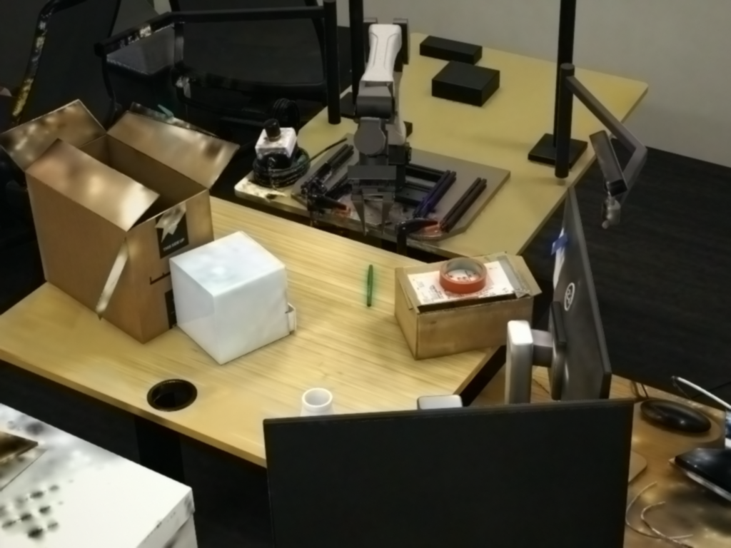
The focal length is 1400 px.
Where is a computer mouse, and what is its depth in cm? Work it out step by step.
Pixel: (698, 420)
Opposite edges: (641, 404), (710, 427)
Span in the image = sqrt((710 - 641)^2 + (427 - 404)^2) = 73 px
Physical span: about 13.5 cm
Distance from the camera = focal length * physical span / span in the image = 1400 * 13.5 / 73 = 258.9 cm
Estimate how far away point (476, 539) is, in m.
2.08
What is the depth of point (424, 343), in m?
2.64
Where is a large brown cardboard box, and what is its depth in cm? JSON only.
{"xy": [123, 238], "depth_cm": 258.9}
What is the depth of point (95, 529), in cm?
206.4
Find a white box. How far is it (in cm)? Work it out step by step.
Pixel: (220, 295)
Opposite edges: (210, 242), (253, 351)
Span in the image = sqrt((253 - 210)^2 + (351 - 242)^2) = 117 px
Physical span: about 22.6 cm
Distance from the camera = focal length * physical span / span in the image = 1400 * 22.6 / 117 = 270.4 cm
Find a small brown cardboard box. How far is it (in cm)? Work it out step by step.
Pixel: (418, 295)
Opposite edges: (395, 316), (541, 293)
Span in the image = sqrt((541 - 395)^2 + (316 - 293)^2) = 148 px
Physical span: about 29.3 cm
Distance from the camera = focal length * physical span / span in the image = 1400 * 29.3 / 148 = 277.2 cm
